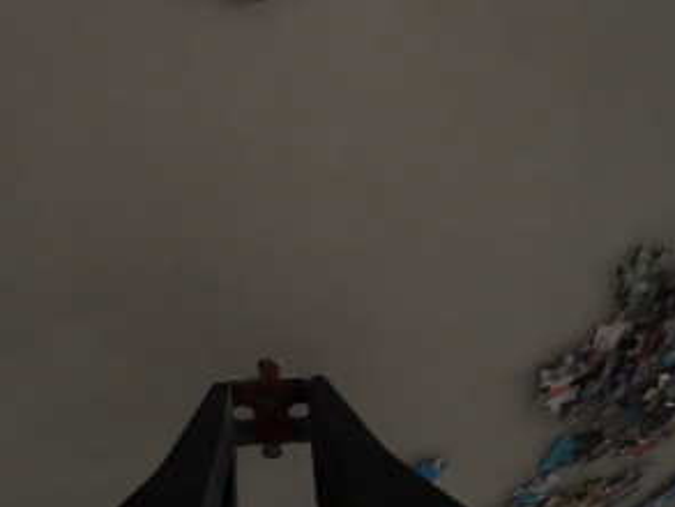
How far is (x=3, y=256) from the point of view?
12.3 centimetres

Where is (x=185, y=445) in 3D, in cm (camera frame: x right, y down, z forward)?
(-2.2, 2.9, 7.8)

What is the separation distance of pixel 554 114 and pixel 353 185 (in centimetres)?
5.3

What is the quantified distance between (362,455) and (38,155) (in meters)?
0.094

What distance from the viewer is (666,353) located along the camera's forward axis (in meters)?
0.181

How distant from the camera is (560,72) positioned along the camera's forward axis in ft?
0.405

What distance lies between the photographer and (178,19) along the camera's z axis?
104 mm

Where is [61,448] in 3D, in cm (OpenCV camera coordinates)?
(-8.7, 6.5, 16.0)

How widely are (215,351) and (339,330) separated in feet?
0.111

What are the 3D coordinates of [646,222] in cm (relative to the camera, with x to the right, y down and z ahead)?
(9.2, -0.8, 15.1)

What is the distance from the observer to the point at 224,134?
118 mm

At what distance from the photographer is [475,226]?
0.141m

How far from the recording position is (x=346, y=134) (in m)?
0.123

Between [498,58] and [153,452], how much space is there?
150 millimetres

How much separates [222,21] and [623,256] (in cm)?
12.9

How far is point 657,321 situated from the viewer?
16.9cm

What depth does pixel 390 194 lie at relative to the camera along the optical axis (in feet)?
0.433
